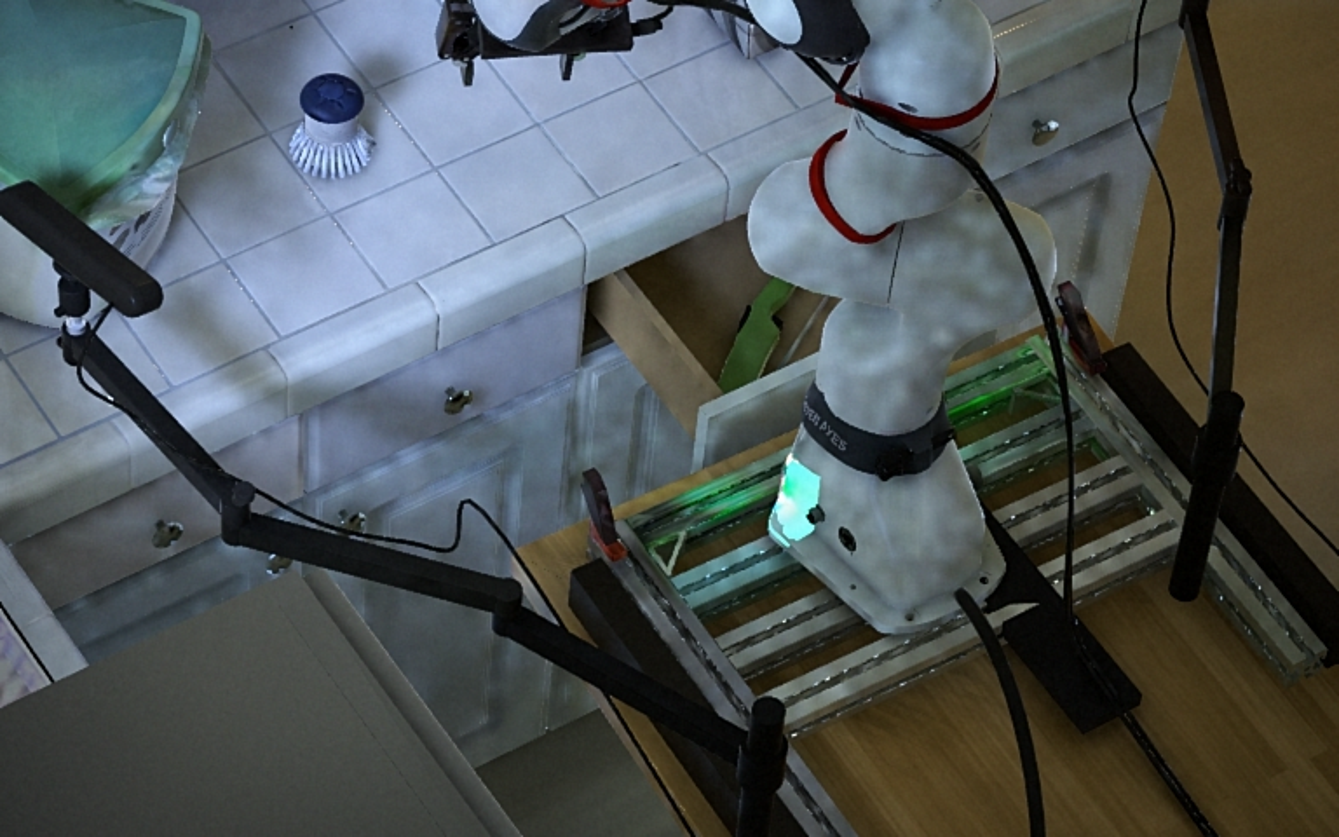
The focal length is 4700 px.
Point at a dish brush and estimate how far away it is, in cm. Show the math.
Location: (344, 135)
Endpoints: (289, 145), (371, 148)
Span in pixels = √((371 − 289)² + (148 − 145)²) = 82 px
Physical span ≈ 7.5 cm
Distance from the camera = focal length × physical span ÷ span in pixels = 4700 × 7.5 ÷ 82 = 429.9 cm
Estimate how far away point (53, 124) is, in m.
4.019
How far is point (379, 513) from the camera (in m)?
4.442
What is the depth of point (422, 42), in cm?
442.6
